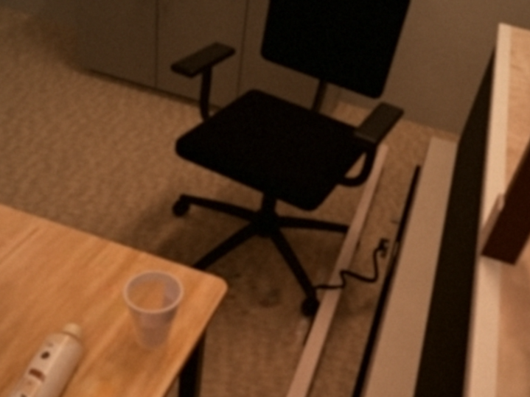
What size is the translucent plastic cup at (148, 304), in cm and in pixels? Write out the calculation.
Real span: about 14.2 cm
Opposite edges: (137, 343), (159, 271)
Apparent span = sqrt((159 - 137)^2 + (343 - 271)^2) = 75 px
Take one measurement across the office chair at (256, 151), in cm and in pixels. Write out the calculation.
Real span: about 57.6 cm
Opposite edges: (174, 147), (375, 159)
Apparent span = sqrt((375 - 174)^2 + (159 - 147)^2) = 201 px
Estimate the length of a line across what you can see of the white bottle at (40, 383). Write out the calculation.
Real span: about 6.8 cm
Opposite edges: (23, 372), (58, 394)
Apparent span = sqrt((58 - 23)^2 + (394 - 372)^2) = 41 px
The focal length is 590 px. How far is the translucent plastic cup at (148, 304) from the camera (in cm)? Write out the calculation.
Depth = focal length * real span / apparent span = 590 * 14.2 / 75 = 111.7 cm
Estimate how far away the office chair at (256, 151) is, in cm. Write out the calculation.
Depth = focal length * real span / apparent span = 590 * 57.6 / 201 = 169.1 cm
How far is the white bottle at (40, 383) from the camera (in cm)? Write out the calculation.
Depth = focal length * real span / apparent span = 590 * 6.8 / 41 = 97.9 cm
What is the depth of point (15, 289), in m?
1.167
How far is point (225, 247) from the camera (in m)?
1.870
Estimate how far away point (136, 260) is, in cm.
128.5
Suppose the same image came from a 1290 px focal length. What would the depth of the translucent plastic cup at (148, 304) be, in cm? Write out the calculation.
Depth = focal length * real span / apparent span = 1290 * 14.2 / 75 = 244.2 cm
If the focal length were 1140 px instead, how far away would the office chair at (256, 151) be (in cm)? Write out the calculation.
Depth = focal length * real span / apparent span = 1140 * 57.6 / 201 = 326.7 cm
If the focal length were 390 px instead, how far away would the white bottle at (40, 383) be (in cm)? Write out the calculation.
Depth = focal length * real span / apparent span = 390 * 6.8 / 41 = 64.7 cm
